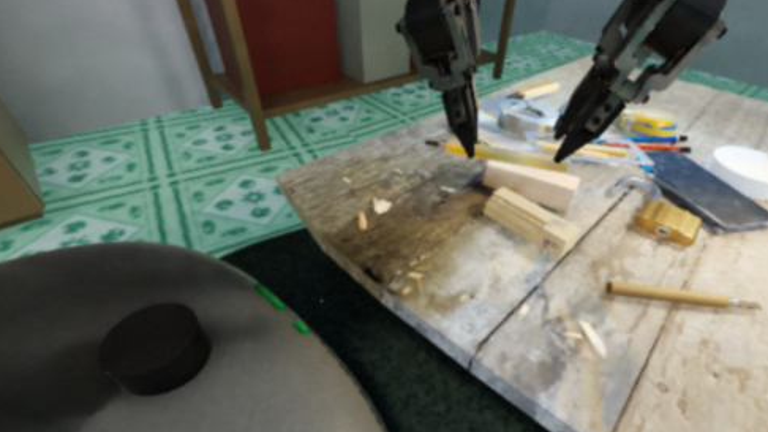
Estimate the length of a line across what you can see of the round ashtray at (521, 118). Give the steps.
Real size ≈ 9.0 cm
Edges: (497, 118), (557, 118)
Size in pixels = 557 − 497 = 60 px
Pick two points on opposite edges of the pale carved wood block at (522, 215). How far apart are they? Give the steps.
Real size ≈ 10.4 cm
Edges: (490, 196), (573, 246)
Size in pixels = √((573 − 490)² + (246 − 196)²) = 97 px
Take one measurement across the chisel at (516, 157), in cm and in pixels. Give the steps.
Real size ≈ 8.1 cm
Edges: (474, 150), (568, 166)
Size in pixels = √((568 − 474)² + (166 − 150)²) = 95 px
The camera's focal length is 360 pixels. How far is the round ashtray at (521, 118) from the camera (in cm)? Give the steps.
Depth = focal length × real size / size in pixels = 360 × 9.0 / 60 = 54.0 cm
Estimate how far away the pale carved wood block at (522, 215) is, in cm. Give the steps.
Depth = focal length × real size / size in pixels = 360 × 10.4 / 97 = 38.6 cm
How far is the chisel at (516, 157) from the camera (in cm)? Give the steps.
Depth = focal length × real size / size in pixels = 360 × 8.1 / 95 = 30.7 cm
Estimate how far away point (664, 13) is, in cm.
19.9
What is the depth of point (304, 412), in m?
0.258
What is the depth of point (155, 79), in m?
1.170
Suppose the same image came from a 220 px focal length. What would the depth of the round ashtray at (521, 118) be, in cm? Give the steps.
Depth = focal length × real size / size in pixels = 220 × 9.0 / 60 = 33.0 cm
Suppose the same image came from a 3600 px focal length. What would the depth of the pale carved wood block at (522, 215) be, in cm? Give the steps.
Depth = focal length × real size / size in pixels = 3600 × 10.4 / 97 = 386.0 cm
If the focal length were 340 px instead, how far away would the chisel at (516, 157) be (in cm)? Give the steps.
Depth = focal length × real size / size in pixels = 340 × 8.1 / 95 = 29.0 cm
